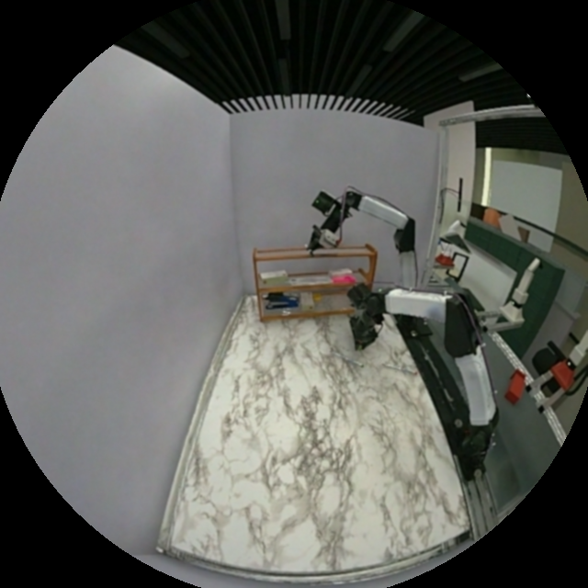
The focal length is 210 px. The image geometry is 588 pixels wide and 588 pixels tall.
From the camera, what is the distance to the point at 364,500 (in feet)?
0.996

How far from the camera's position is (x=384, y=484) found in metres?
0.330

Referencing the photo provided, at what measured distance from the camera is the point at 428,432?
16.95 inches

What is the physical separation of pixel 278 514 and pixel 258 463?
0.483 ft

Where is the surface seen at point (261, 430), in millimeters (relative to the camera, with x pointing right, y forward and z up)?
(-88, 490, -370)

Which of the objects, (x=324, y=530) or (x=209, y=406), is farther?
(x=209, y=406)

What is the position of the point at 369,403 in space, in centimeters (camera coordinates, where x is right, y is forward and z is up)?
(22.7, 55.0, -32.9)

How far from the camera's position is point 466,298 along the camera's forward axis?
0.355 metres

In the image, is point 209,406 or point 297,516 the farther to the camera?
point 209,406

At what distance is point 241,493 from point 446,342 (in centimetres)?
57.5

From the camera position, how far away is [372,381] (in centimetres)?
62.2

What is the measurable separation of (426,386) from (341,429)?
337 mm

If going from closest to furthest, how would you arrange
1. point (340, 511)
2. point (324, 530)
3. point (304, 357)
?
1. point (324, 530)
2. point (340, 511)
3. point (304, 357)

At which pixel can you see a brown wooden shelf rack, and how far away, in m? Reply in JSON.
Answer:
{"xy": [334, 299], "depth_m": 1.030}

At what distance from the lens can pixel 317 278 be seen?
901mm

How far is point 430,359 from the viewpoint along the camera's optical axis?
67.0 centimetres

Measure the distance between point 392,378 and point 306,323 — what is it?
0.423 meters

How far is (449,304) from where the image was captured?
0.342m
